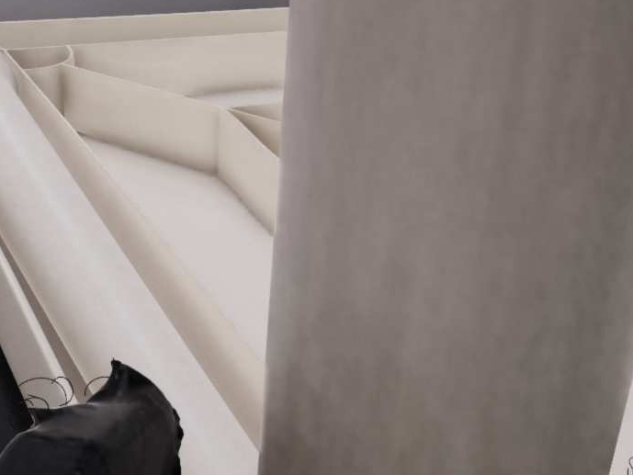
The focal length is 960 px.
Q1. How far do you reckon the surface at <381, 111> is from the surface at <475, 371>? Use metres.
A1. 0.023 m or so.

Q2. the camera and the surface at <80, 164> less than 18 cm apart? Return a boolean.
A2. false

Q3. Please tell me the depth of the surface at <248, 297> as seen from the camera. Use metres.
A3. Around 0.384 m.

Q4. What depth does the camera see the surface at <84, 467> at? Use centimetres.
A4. 8.1 cm.

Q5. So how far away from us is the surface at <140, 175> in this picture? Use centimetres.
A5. The depth is 48.6 cm.

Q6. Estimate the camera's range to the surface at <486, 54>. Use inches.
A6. 2.7 in.

